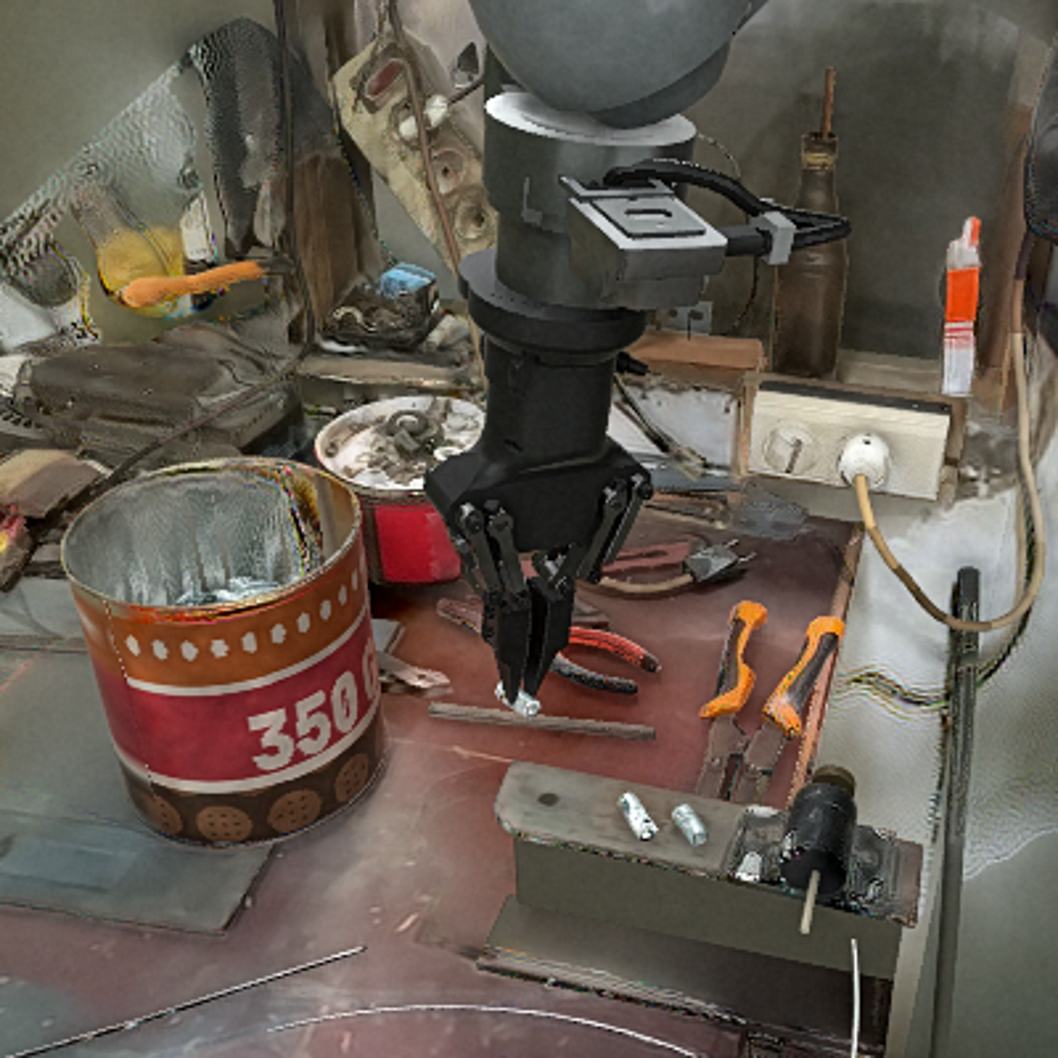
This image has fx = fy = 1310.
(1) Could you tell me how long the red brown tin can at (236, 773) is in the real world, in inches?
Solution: 8 inches.
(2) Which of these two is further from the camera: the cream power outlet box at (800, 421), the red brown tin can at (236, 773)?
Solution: The cream power outlet box.
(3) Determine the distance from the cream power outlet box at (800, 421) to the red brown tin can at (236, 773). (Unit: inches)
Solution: 17 inches.
